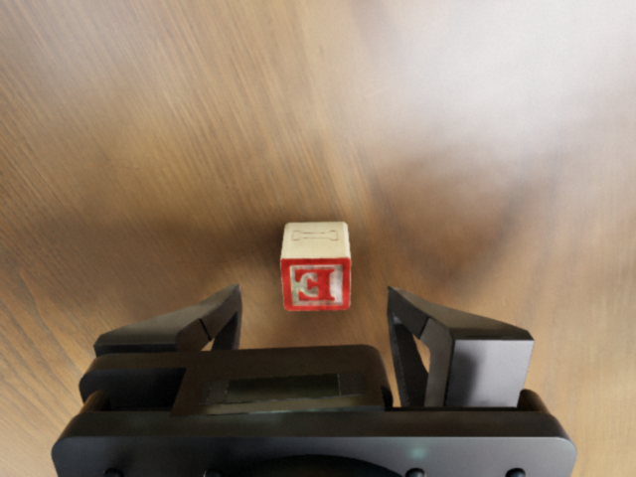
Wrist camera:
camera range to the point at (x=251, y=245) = 21.4 centimeters
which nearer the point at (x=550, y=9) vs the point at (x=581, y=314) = The point at (x=550, y=9)
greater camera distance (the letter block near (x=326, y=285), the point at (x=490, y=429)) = The letter block near (x=326, y=285)
